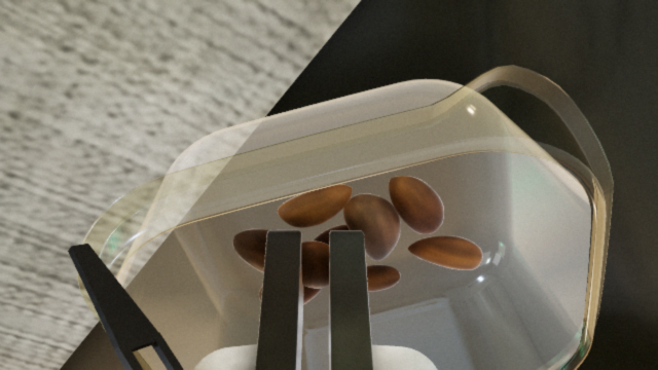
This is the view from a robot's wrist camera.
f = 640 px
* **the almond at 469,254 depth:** 15 cm
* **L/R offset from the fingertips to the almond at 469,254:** Right by 4 cm
